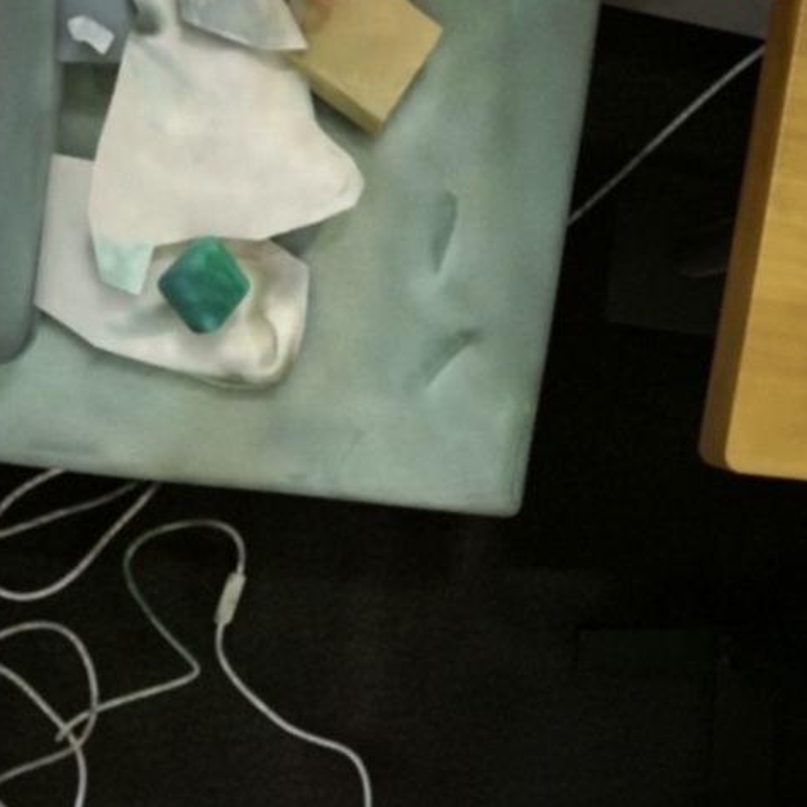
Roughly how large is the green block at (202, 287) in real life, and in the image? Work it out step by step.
Actual size ≈ 6.1 cm
Edges: (174, 311), (235, 261)
Size in pixels = √((235 − 174)² + (311 − 261)²) = 79 px
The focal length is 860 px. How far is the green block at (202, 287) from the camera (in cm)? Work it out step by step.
Depth = focal length × actual size / size in pixels = 860 × 6.1 / 79 = 66.4 cm
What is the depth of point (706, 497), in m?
1.387
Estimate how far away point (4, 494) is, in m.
1.188
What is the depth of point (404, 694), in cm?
132.1
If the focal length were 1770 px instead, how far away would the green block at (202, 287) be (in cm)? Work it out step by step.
Depth = focal length × actual size / size in pixels = 1770 × 6.1 / 79 = 136.7 cm
